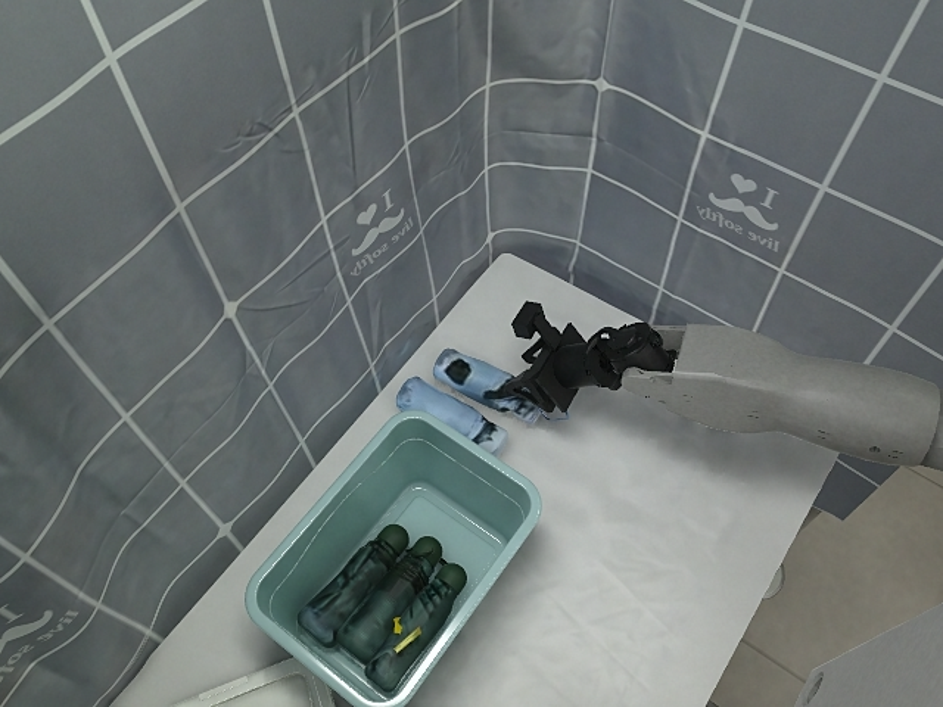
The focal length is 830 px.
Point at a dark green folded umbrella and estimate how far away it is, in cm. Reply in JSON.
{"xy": [374, 617], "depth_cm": 102.5}
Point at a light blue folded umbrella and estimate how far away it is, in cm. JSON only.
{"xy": [467, 373], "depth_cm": 121.0}
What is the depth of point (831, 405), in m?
0.89
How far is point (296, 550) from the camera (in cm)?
96.0
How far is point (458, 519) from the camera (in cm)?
114.2
